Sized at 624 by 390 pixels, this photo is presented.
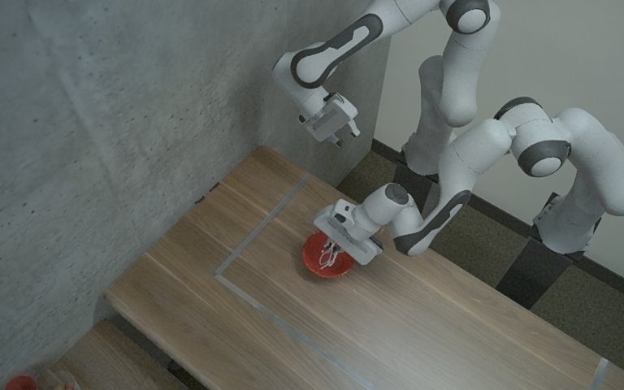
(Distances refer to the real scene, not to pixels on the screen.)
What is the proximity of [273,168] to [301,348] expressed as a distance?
639 millimetres

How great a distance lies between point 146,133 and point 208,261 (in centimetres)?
45.9

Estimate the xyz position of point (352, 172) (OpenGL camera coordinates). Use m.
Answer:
(0.220, 0.122, -2.956)

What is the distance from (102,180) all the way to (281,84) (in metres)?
0.533

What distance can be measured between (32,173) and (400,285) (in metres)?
1.037

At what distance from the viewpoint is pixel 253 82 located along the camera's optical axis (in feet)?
5.532

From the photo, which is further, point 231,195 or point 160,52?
point 231,195

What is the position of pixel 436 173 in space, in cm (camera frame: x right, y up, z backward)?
(42.9, 7.4, -186.0)

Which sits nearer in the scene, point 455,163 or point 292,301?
point 455,163

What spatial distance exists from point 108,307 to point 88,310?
87mm

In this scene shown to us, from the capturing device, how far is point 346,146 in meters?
2.694

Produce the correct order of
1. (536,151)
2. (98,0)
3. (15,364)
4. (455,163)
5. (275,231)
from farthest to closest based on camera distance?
(275,231), (15,364), (455,163), (536,151), (98,0)

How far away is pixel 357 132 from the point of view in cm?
149.5

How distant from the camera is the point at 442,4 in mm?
1337

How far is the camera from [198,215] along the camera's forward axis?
68.91 inches

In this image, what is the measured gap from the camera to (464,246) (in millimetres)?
2711

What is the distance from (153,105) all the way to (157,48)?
0.156 meters

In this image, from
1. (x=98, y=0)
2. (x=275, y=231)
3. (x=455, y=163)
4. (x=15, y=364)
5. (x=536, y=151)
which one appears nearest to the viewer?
(x=98, y=0)

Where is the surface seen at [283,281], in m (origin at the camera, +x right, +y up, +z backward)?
(-0.087, -0.260, -1.626)

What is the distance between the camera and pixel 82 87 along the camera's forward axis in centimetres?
114.8

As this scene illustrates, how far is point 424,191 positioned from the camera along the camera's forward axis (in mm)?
1905

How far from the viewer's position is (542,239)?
1.721 metres

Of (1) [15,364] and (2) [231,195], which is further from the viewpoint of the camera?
(2) [231,195]
